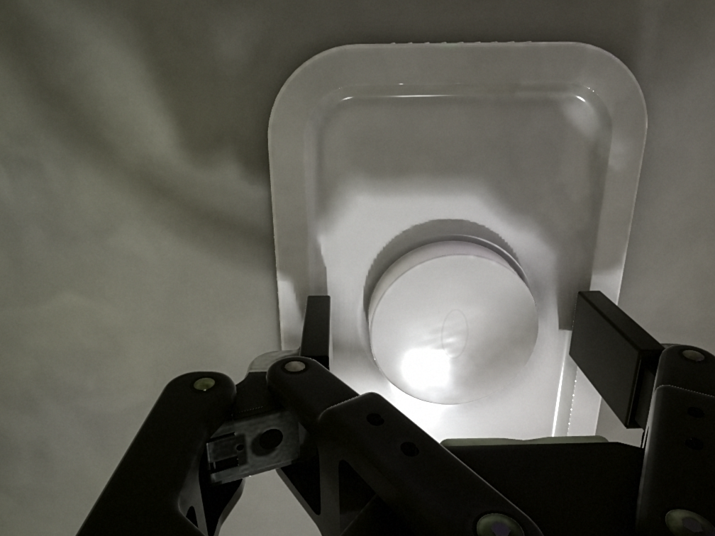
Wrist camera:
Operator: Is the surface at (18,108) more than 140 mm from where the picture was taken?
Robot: Yes.
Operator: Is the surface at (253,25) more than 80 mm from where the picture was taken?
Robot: Yes.
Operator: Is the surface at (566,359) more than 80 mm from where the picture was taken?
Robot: Yes.
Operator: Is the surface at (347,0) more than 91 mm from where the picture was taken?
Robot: Yes.
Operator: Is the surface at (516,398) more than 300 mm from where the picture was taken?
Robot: No.
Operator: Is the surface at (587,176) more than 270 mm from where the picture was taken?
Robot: No.
